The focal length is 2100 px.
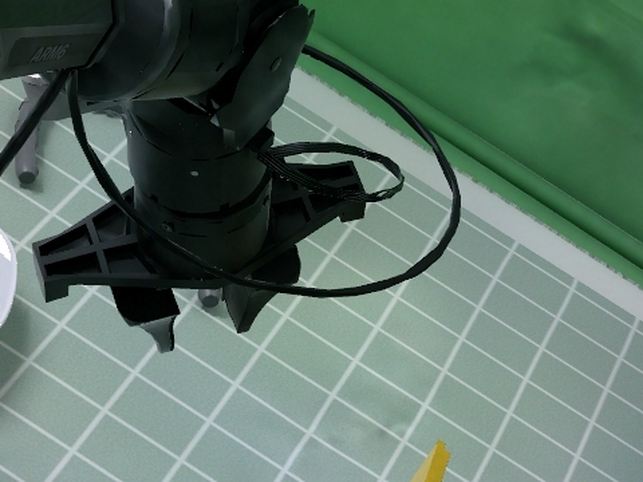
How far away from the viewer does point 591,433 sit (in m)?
1.277

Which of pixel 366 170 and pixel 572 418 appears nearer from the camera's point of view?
pixel 572 418

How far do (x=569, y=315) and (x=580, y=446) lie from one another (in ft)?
0.411

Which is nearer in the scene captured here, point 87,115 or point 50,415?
point 50,415

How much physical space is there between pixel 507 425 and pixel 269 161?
47.5 centimetres

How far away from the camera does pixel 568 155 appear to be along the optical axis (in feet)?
4.715

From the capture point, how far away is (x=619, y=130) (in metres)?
1.415

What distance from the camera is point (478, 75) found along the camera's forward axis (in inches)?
56.40

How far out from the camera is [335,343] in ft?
4.041

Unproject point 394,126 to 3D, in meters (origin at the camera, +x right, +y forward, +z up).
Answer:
(0.050, 1.437, 0.078)

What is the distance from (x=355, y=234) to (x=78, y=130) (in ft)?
2.057

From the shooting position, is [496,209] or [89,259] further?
[496,209]

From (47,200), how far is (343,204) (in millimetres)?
350

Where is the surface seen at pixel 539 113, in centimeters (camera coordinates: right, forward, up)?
(14.8, 143.0, 8.7)

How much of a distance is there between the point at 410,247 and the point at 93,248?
0.480 meters

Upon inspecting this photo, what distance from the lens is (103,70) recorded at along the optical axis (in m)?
0.676

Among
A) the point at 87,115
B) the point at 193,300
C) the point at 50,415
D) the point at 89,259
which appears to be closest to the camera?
the point at 89,259

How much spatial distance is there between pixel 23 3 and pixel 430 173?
0.838 metres

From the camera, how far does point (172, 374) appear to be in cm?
114.8

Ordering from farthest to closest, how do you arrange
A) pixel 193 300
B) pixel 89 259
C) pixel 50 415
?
1. pixel 193 300
2. pixel 50 415
3. pixel 89 259

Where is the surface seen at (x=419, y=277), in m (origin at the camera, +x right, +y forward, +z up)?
(0.062, 1.319, -0.023)

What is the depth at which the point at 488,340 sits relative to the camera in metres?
1.301

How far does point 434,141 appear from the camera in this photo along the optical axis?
2.921ft
